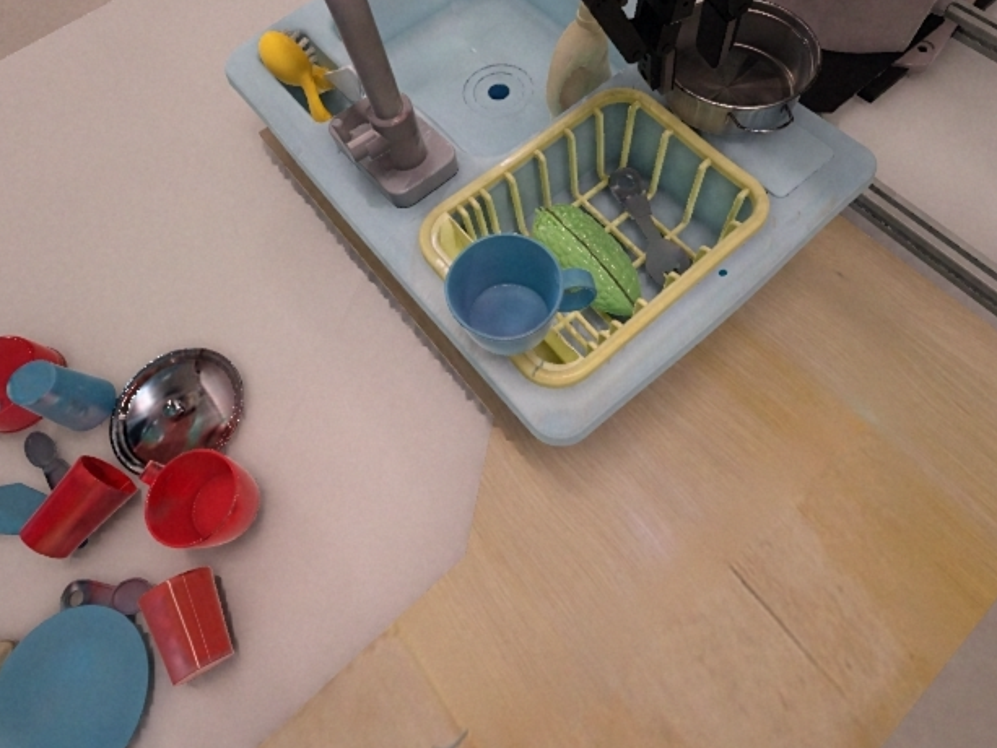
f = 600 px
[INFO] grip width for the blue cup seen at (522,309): 0.059 m
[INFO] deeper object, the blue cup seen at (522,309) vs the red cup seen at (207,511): the red cup
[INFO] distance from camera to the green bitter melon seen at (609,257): 0.374 m
